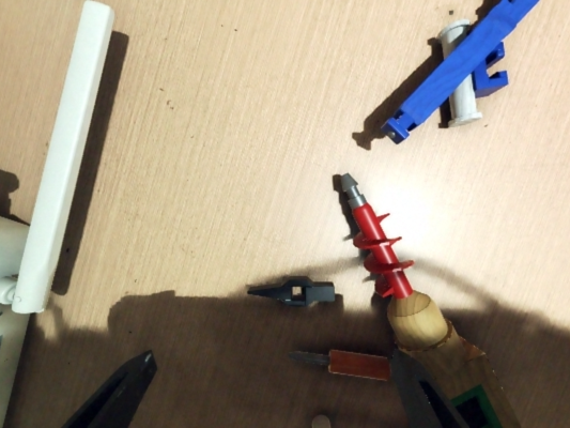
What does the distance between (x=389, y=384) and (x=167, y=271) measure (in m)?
0.155

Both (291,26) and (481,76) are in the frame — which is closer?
(481,76)

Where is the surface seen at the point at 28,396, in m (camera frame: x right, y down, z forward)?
(-0.169, 0.121, 0.165)

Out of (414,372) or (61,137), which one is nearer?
(414,372)

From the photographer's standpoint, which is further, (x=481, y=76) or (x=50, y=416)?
(x=50, y=416)

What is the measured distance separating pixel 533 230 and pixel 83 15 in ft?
0.878

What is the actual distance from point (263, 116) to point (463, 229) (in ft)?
0.448

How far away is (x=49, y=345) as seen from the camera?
0.162m

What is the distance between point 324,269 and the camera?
143 mm

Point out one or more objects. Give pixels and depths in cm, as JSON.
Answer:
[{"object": "light wooden block", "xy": [463, 382], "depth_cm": 10.8}, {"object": "orange handle", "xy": [341, 358], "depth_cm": 13.5}, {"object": "dark pointed bar", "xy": [312, 290], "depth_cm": 13.5}]

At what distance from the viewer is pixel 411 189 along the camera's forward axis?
0.136 metres

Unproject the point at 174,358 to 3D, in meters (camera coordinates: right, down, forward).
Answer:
(-0.070, 0.092, 0.154)

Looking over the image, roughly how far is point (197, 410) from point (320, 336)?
93 mm

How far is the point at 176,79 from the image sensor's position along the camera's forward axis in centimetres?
14.6

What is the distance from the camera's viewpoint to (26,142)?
0.514 ft

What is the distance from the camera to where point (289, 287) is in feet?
0.448

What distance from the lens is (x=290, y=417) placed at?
5.86 inches

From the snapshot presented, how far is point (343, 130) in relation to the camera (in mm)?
138
